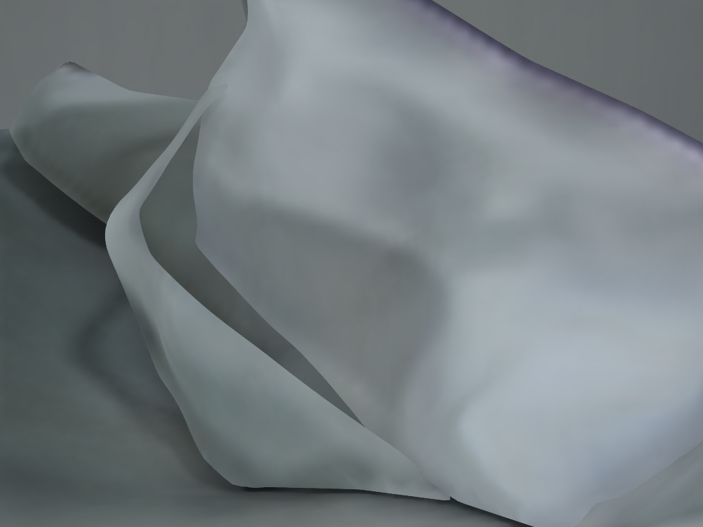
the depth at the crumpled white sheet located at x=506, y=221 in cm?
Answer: 40.7 cm
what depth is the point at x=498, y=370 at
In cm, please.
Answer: 37.3 cm
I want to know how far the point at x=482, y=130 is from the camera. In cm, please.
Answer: 41.9 cm
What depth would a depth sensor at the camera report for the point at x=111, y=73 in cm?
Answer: 138.1 cm
